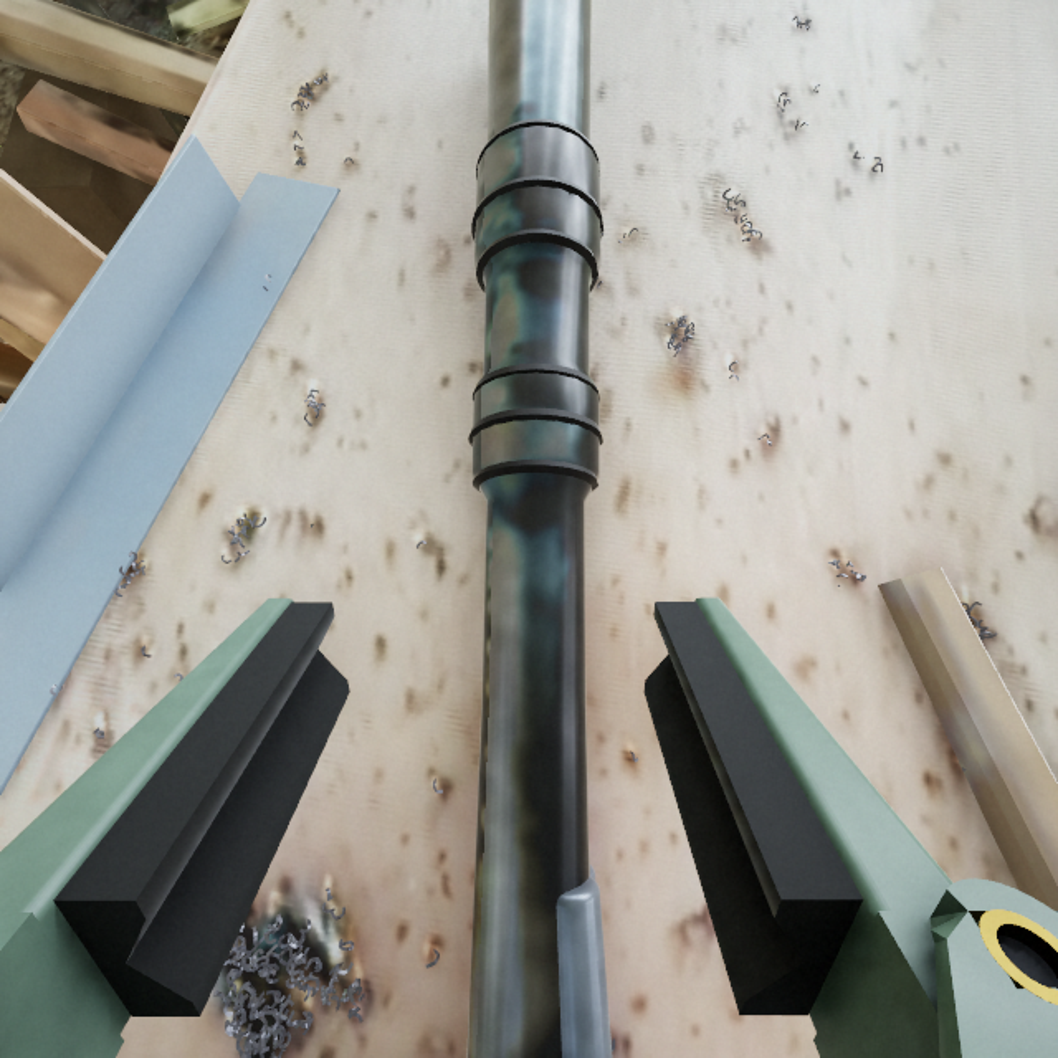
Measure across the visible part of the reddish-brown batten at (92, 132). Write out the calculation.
True size: about 5.3 cm
Endpoints: (82, 155), (104, 109)
Apparent size = sqrt((104 - 82)^2 + (155 - 109)^2) = 51 px
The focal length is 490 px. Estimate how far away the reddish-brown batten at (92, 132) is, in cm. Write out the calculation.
Distance = focal length * true size / apparent size = 490 * 5.3 / 51 = 50.9 cm
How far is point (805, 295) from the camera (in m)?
0.157
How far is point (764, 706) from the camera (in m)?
0.065
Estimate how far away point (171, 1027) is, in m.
0.110
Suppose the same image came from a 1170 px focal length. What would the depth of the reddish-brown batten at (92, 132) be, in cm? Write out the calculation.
Distance = focal length * true size / apparent size = 1170 * 5.3 / 51 = 121.6 cm
